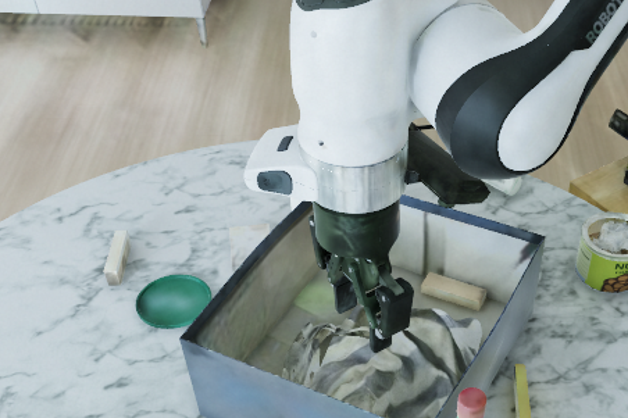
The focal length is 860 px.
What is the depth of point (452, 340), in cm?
92.0
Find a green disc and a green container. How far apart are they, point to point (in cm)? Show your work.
Green disc: pixel (188, 300), depth ≈ 102.8 cm
Green container: pixel (591, 261), depth ≈ 104.1 cm
Difference in the image plane ≈ 48.6 cm
Depth difference = 104.1 − 102.8 = 1.3 cm
Distance = √(difference in the image plane² + depth difference²) = √(48.6² + 1.3²) = 48.6 cm
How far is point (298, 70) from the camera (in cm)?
62.3
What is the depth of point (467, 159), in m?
0.616
